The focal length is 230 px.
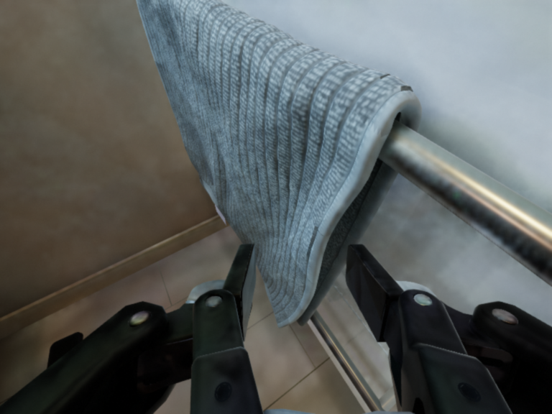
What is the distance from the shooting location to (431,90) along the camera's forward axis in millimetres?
83

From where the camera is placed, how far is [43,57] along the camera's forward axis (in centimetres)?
39.1

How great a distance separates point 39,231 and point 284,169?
29.60 inches

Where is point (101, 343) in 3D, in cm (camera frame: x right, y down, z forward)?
(-4.1, 3.2, 5.6)

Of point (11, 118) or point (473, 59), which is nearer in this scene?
point (473, 59)

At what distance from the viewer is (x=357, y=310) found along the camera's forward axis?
0.735ft

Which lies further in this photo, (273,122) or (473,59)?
(273,122)

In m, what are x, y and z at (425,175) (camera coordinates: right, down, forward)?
(0.041, -0.009, 0.065)

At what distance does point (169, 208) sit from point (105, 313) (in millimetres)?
417

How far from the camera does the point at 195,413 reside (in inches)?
1.50

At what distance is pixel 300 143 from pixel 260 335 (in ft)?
2.51

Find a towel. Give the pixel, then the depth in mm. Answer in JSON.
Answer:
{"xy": [284, 186], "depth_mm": 143}

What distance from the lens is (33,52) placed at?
1.251 feet

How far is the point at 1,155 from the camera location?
0.45 m

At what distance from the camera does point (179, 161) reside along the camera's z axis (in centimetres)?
66.2

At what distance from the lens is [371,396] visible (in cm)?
21.9

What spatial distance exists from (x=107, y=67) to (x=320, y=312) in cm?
57.3
